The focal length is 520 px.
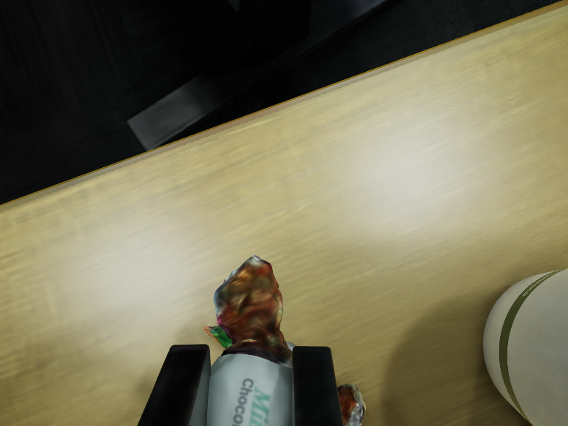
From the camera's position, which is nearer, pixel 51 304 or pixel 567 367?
pixel 567 367

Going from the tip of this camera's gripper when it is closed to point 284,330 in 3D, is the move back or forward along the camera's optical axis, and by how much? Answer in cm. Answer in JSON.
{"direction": "forward", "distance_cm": 11.1}

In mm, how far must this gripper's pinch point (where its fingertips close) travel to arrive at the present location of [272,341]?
10

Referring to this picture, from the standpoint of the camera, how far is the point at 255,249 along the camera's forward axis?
214 mm

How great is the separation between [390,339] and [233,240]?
75mm

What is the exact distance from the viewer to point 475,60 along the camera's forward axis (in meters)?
0.223

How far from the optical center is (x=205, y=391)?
0.303ft

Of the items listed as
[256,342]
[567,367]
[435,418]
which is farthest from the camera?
[435,418]

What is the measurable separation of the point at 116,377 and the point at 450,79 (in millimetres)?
185

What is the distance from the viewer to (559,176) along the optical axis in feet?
0.715

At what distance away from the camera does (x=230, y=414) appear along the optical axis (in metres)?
0.092

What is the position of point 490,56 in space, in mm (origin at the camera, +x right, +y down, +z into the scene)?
(89, -67, 223)

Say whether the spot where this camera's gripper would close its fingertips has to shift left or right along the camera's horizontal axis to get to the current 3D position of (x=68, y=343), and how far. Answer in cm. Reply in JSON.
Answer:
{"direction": "left", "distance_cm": 8.0}

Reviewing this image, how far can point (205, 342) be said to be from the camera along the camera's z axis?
0.688 feet

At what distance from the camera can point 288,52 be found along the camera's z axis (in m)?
0.885

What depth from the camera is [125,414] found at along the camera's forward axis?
0.206 metres

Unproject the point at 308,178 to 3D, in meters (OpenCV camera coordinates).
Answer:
(0.010, -0.014, 0.217)

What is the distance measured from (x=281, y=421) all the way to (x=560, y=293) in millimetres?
105

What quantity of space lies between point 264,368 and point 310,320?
11.6cm

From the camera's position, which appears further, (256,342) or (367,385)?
(367,385)

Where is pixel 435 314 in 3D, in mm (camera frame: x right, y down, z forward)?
(61, 41, 211)

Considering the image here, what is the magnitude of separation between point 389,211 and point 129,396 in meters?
0.128

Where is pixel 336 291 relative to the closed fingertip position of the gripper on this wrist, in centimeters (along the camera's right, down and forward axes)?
(2.8, -0.2, 11.2)

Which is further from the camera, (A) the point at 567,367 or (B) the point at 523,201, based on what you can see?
(B) the point at 523,201

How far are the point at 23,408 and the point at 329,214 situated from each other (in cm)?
14.4

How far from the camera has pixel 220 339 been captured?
199 millimetres

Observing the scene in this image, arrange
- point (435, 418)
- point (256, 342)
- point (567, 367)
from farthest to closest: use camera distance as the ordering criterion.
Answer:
point (435, 418) → point (567, 367) → point (256, 342)
